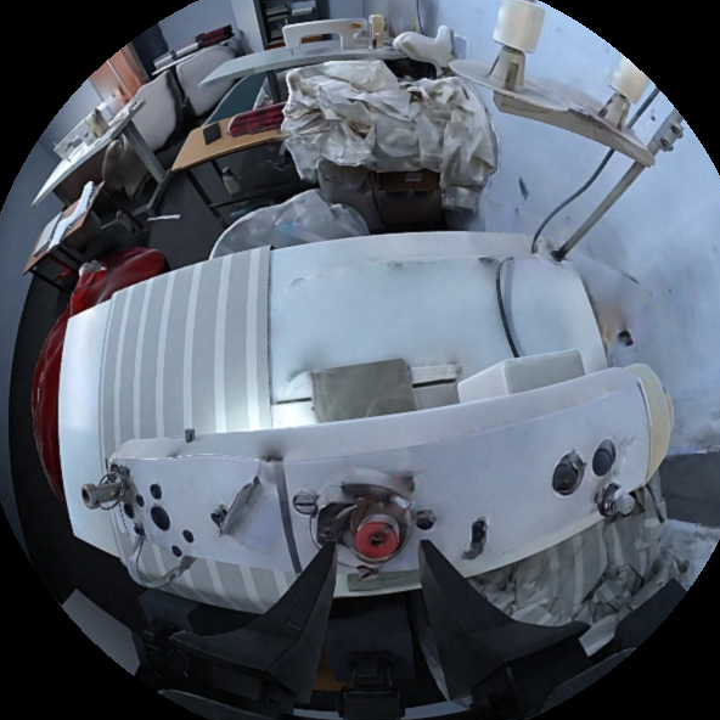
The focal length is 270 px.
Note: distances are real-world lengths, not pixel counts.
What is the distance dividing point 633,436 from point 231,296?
0.509m

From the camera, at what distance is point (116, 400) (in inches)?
14.05

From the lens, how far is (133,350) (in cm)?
37.7

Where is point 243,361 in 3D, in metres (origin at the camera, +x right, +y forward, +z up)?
(-0.165, 0.365, -0.003)

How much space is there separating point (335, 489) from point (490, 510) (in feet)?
0.283

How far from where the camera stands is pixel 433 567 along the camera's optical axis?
79 mm

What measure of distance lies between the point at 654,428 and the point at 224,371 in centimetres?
50.0

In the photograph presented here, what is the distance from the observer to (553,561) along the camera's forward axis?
1.163ft

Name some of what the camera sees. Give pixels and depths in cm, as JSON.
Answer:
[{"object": "white sewing machine", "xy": [506, 471], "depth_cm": 12.7}, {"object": "thread stand", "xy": [533, 97], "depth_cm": 10.3}]

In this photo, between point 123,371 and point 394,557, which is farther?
point 123,371

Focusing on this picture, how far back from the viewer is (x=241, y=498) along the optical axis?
116 mm

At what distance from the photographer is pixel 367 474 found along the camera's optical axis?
0.132 m

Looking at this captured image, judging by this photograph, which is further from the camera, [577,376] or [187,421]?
[187,421]

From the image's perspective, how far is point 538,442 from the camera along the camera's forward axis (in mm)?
131

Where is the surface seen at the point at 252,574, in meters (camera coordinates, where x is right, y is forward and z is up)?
(-0.161, 0.292, -0.315)

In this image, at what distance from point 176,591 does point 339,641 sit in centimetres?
31.7

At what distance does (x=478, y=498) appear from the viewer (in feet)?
0.408

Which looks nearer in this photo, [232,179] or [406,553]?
[406,553]
